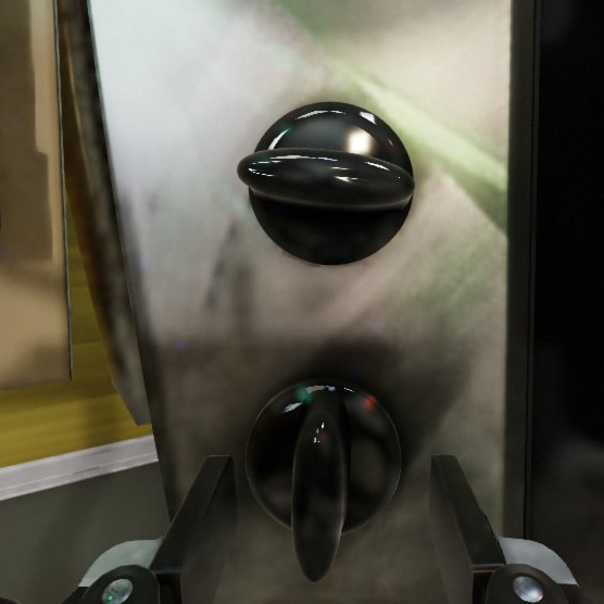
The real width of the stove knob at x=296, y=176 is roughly 4.6 centimeters.
